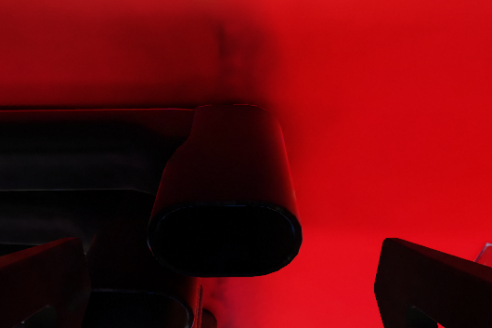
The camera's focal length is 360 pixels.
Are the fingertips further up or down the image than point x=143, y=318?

Up.

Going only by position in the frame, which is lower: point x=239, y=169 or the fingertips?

The fingertips.

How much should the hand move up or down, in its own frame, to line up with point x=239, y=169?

0.7 inches up.

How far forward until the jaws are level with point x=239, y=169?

~0.3 inches.

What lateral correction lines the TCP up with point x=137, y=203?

1.2 inches to the left.

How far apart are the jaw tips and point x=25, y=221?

~3.0 inches.

